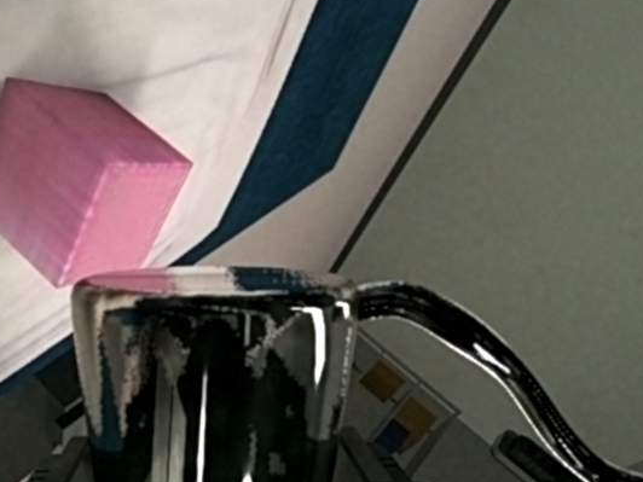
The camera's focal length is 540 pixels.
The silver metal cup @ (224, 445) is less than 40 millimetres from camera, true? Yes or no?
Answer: No
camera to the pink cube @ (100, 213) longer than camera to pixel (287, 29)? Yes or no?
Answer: No
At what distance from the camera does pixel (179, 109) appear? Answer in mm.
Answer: 375 millimetres
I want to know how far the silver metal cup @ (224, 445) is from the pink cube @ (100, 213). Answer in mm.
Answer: 173 millimetres
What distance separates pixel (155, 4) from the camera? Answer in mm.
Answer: 302 millimetres
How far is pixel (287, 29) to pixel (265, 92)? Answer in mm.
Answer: 48 millimetres
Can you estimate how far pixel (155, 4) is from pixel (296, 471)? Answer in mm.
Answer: 271 millimetres
